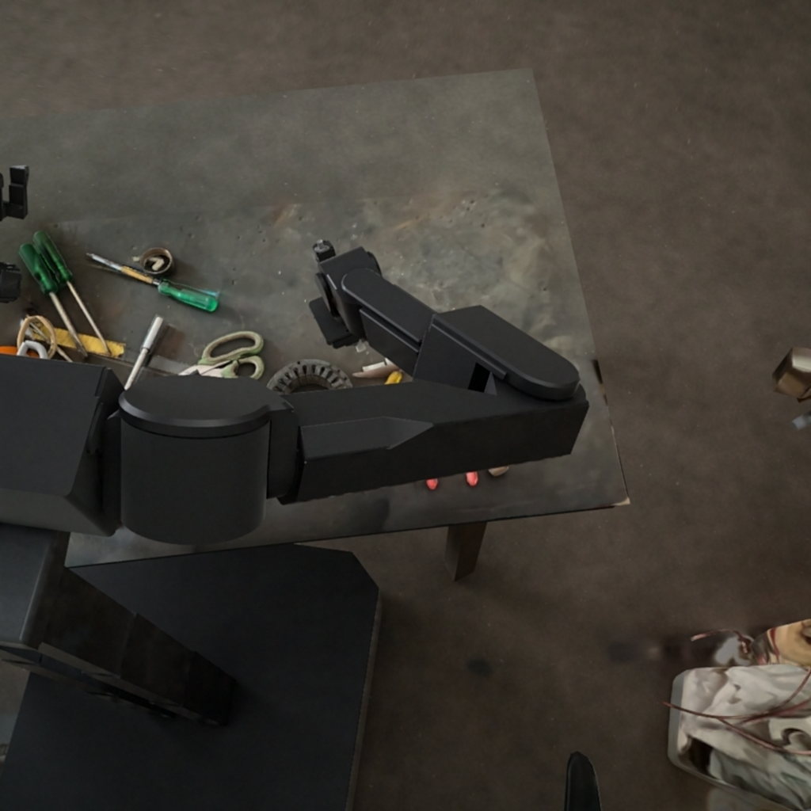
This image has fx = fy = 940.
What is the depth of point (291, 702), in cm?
168.0
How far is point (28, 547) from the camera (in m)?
0.808
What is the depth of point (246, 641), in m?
1.722
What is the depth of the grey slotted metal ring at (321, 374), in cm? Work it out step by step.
Physical size: about 10.4 cm
Opposite edges: (270, 379), (342, 372)
Size in the image = sqrt((342 - 270)^2 + (379 - 372)^2) = 72 px
Depth = focal length * physical size / size in the image = 940 * 10.4 / 72 = 135.8 cm
